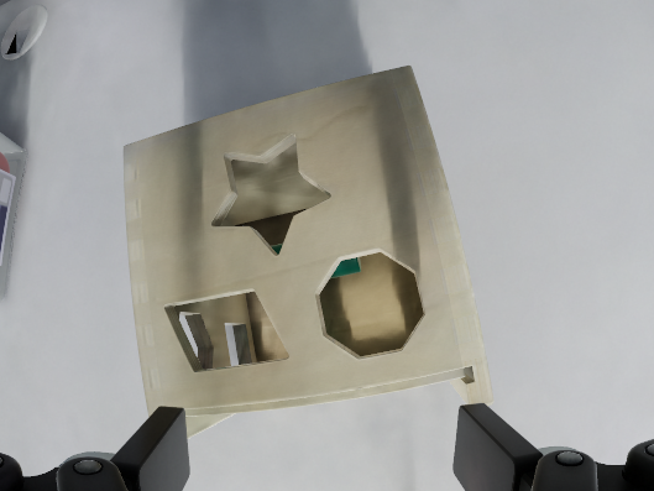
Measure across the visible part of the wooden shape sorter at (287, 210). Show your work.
Actual size ≈ 12.3 cm
Opposite edges: (269, 100), (319, 395)
Apparent size = √((319 - 269)² + (395 - 100)²) = 299 px
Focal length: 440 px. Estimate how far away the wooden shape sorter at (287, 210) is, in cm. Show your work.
Depth = focal length · actual size / apparent size = 440 · 12.3 / 299 = 18.1 cm
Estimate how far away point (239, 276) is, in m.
0.174
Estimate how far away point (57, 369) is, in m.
0.339
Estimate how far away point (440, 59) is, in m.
0.326
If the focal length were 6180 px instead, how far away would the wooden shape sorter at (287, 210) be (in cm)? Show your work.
Depth = focal length · actual size / apparent size = 6180 · 12.3 / 299 = 254.2 cm
